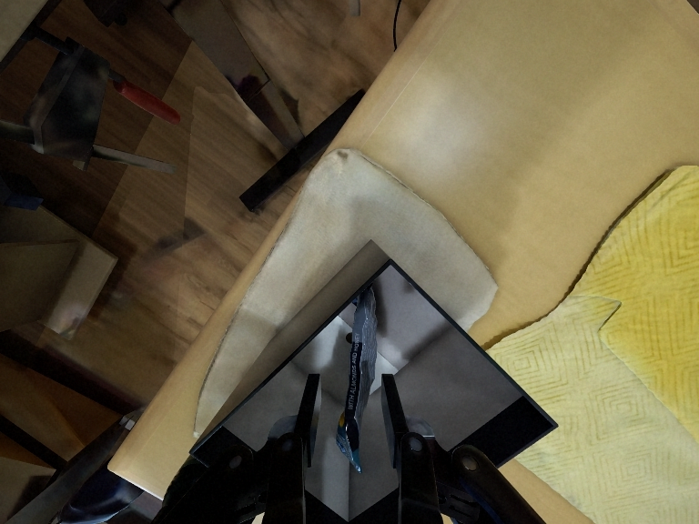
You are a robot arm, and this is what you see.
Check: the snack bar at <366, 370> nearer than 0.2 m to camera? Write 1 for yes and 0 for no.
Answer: 1
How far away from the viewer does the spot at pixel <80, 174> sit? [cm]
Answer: 95 cm.
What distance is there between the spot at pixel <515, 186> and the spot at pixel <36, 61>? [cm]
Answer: 181 cm.
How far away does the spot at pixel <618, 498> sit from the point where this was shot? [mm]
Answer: 246 mm.
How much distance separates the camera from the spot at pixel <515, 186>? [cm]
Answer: 19 cm.
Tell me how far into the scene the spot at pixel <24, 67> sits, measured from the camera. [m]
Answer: 0.87 m.
